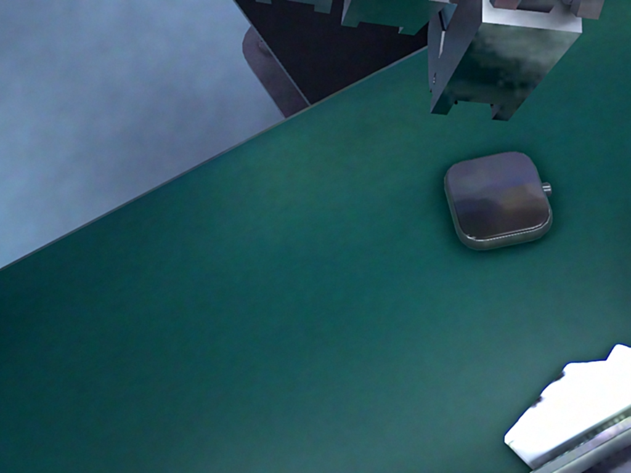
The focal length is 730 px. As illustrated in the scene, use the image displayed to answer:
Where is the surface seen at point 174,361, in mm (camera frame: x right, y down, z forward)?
(-59, 52, 304)

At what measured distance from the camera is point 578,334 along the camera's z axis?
277mm

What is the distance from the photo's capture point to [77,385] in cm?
30.7

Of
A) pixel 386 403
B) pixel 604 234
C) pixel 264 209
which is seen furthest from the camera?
pixel 264 209

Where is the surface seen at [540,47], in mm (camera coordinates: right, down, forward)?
(61, -51, 197)

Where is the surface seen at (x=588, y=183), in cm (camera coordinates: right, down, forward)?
(11.7, -2.3, 31.1)

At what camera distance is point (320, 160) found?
0.346 m

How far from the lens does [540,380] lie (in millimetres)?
271

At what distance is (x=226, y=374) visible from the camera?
11.67 inches

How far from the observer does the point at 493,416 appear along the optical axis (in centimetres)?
26.7

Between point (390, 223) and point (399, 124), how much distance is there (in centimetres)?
5.6

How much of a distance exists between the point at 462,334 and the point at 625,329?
0.199 feet

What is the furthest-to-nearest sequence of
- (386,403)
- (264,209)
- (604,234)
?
(264,209), (604,234), (386,403)

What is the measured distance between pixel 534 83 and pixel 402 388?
12.6 cm

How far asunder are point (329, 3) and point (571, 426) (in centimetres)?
16.9

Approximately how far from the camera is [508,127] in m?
0.335

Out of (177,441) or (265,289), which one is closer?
(177,441)

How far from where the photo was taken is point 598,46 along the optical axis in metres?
0.350

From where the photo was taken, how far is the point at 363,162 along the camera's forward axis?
0.340 meters

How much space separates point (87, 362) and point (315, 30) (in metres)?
0.687

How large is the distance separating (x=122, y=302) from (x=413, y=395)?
0.136 metres

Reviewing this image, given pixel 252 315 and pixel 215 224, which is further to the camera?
pixel 215 224

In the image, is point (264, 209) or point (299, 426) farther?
point (264, 209)
